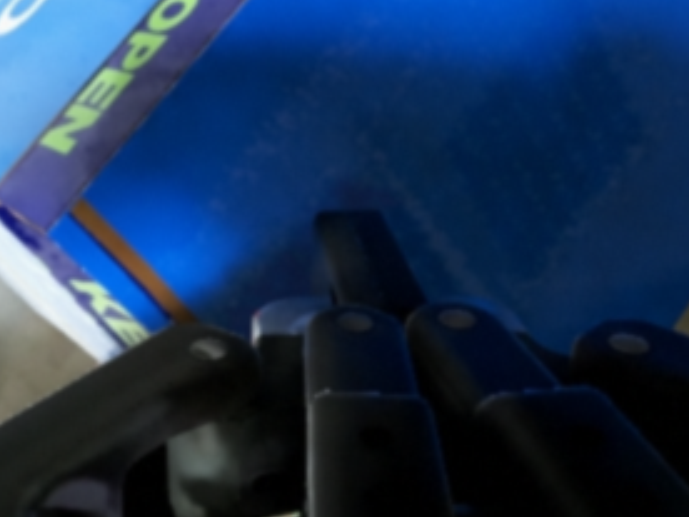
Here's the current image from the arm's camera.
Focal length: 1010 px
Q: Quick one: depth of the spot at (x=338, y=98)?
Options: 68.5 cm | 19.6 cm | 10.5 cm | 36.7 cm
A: 19.6 cm
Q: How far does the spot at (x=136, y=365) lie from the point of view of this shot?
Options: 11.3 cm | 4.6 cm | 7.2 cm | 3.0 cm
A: 11.3 cm
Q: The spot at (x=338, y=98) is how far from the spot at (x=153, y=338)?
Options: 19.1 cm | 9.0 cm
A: 9.0 cm
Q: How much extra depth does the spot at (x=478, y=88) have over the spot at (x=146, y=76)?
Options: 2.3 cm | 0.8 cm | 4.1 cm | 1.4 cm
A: 4.1 cm
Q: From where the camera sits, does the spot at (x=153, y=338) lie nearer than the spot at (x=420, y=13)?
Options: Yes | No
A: Yes
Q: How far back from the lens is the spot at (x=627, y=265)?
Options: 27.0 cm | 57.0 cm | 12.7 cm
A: 27.0 cm
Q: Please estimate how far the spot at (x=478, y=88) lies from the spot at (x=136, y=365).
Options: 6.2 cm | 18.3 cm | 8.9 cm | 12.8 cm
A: 12.8 cm
